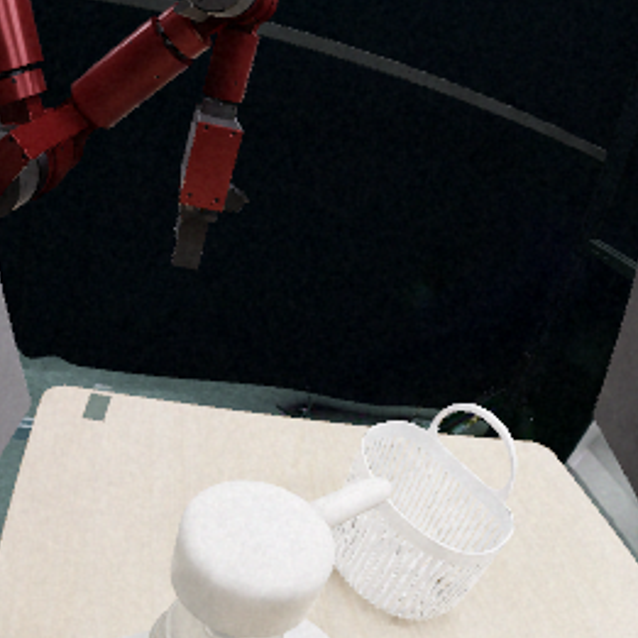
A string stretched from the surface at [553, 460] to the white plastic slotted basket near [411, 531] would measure 0.401 m.
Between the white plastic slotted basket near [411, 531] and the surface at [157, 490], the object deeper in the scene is the surface at [157, 490].
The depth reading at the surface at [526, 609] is 0.427 m.
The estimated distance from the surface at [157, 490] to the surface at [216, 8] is 0.404 m.
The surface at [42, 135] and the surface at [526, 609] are 0.599 m apart.
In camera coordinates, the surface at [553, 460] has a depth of 0.672 m.
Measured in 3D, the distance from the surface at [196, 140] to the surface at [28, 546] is 0.379 m.
